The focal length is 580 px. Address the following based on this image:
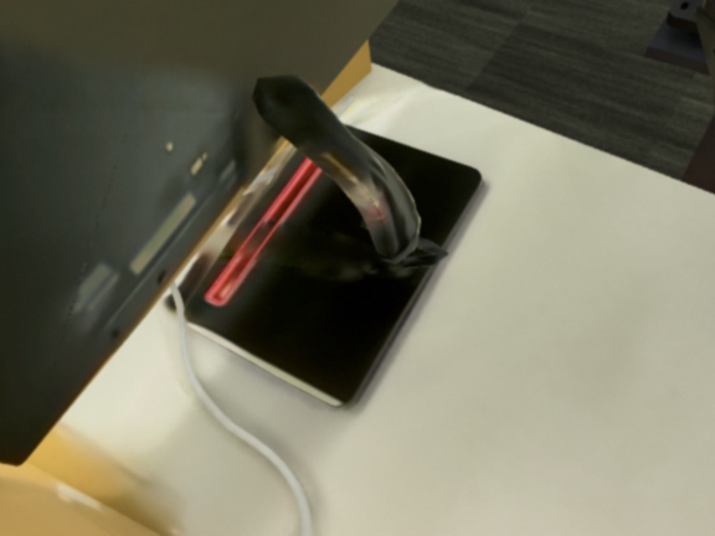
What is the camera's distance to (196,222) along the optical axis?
35.9 centimetres

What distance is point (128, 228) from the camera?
1.023 feet

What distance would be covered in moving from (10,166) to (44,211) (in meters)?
0.027

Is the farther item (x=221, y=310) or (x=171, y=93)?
(x=221, y=310)

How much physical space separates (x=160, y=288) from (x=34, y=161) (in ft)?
0.378

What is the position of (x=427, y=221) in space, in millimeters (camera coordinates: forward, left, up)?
(465, -57, 38)

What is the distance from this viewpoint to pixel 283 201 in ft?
1.632

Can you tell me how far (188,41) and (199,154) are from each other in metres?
0.064

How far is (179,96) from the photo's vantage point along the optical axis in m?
0.312

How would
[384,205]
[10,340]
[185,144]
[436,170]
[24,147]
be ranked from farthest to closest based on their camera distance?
[436,170]
[384,205]
[185,144]
[10,340]
[24,147]

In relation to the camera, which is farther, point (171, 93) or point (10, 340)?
point (171, 93)

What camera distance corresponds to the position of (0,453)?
0.290 metres

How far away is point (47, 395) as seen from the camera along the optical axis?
11.94 inches

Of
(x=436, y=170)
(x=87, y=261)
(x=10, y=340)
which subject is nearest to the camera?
(x=10, y=340)

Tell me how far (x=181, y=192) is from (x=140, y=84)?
0.226 ft

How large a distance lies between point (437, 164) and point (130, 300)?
27.8cm

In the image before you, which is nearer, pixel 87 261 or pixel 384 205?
pixel 87 261

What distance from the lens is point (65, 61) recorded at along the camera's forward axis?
249 millimetres

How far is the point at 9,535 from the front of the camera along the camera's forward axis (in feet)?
0.855

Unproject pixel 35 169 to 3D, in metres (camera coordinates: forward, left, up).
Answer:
(0.254, 0.140, 0.043)

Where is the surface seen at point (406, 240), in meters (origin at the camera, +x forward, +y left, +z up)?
(0.407, -0.035, 0.020)

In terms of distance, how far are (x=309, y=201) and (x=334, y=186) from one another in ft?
0.083

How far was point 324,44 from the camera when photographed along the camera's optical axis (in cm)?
42.2
